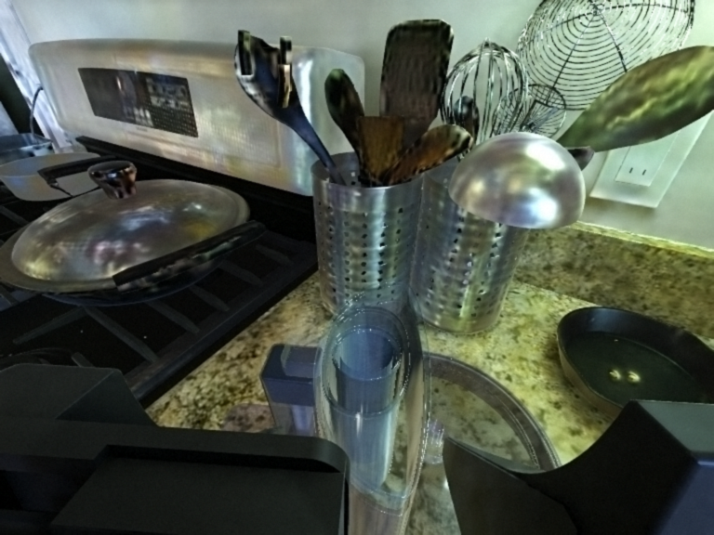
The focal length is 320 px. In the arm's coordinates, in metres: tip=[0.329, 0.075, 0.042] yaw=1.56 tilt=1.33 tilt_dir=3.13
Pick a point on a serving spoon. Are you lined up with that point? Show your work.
Serving spoon: at (648, 113)
Where the gripper would land, going straight down: (361, 518)
Offset right in the image ≈ 0.200 m
Offset up in the image ≈ 0.193 m
Image right, in the arm's axes = (cos(yaw), sin(yaw)) = (cos(1.56), sin(1.56)) = (0.011, 1.000)
Image up, in the arm's axes = (-sin(yaw), cos(yaw)) = (-1.000, 0.011)
Move = offset right × image right + offset up × image up = 0.200 × (0.011, 1.000) + 0.193 × (-1.000, 0.011) = (-0.191, 0.202) m
Target = tip + move = (0.329, 0.075) + (-0.191, 0.202) = (0.138, 0.277) m
Distance to move = √((-0.191)² + 0.202²) = 0.278 m
Lined up (within 0.02 m)? 0.278 ≥ 0.02, so no
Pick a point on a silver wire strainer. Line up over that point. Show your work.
Silver wire strainer: at (683, 12)
Where the gripper would land, going straight down: (361, 518)
Offset right in the image ≈ 0.245 m
Offset up in the image ≈ 0.268 m
Image right, in the arm's axes = (cos(yaw), sin(yaw)) = (cos(1.56), sin(1.56)) = (0.011, 1.000)
Image up, in the arm's axes = (-sin(yaw), cos(yaw)) = (-1.000, 0.011)
Move = offset right × image right + offset up × image up = 0.245 × (0.011, 1.000) + 0.268 × (-1.000, 0.011) = (-0.265, 0.248) m
Target = tip + move = (0.329, 0.075) + (-0.265, 0.248) = (0.064, 0.323) m
Distance to move = √((-0.265)² + 0.248²) = 0.363 m
Lined up to begin with (within 0.02 m)? 0.363 ≥ 0.02, so no
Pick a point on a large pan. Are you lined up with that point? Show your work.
Large pan: at (131, 281)
Where the gripper would land, going straight down: (361, 518)
Offset right in the image ≈ -0.192 m
Offset up in the image ≈ 0.117 m
Image right, in the arm's axes = (cos(yaw), sin(yaw)) = (cos(1.56), sin(1.56)) = (0.011, 1.000)
Image up, in the arm's axes = (-sin(yaw), cos(yaw)) = (-1.000, 0.011)
Move = offset right × image right + offset up × image up = -0.192 × (0.011, 1.000) + 0.117 × (-1.000, 0.011) = (-0.119, -0.191) m
Target = tip + move = (0.329, 0.075) + (-0.119, -0.191) = (0.210, -0.116) m
Distance to move = √((-0.119)² + (-0.191)²) = 0.225 m
Lined up (within 0.02 m)? 0.225 ≥ 0.02, so no
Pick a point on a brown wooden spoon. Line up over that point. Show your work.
Brown wooden spoon: at (420, 151)
Where the gripper would land, going straight down: (361, 518)
Offset right in the image ≈ 0.041 m
Offset up in the image ≈ 0.217 m
Image right, in the arm's axes = (cos(yaw), sin(yaw)) = (cos(1.56), sin(1.56)) = (0.011, 1.000)
Image up, in the arm's axes = (-sin(yaw), cos(yaw)) = (-1.000, 0.011)
Move = offset right × image right + offset up × image up = 0.041 × (0.011, 1.000) + 0.217 × (-1.000, 0.011) = (-0.217, 0.043) m
Target = tip + move = (0.329, 0.075) + (-0.217, 0.043) = (0.112, 0.118) m
Distance to move = √((-0.217)² + 0.043²) = 0.221 m
Lined up to begin with (within 0.02 m)? 0.221 ≥ 0.02, so no
